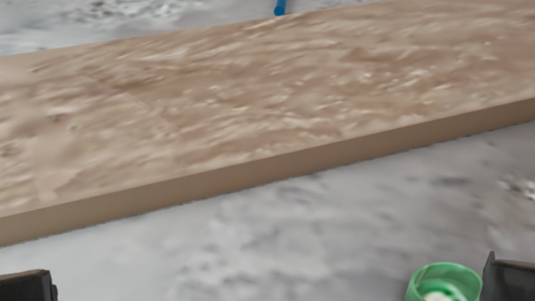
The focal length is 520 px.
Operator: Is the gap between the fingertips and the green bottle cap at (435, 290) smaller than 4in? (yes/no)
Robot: no
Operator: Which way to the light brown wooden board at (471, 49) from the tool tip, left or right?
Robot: right
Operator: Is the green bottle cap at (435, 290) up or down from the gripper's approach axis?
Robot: down
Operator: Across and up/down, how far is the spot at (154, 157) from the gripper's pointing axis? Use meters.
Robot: left: 0.065m, then down: 0.016m
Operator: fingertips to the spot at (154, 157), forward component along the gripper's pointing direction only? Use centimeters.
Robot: 18.3cm
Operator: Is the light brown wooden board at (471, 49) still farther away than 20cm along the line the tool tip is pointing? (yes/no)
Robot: yes
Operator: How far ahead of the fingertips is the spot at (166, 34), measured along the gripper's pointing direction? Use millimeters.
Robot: 314mm
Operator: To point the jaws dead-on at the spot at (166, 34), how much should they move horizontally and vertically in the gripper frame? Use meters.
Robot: left: 0.080m, then up: 0.045m
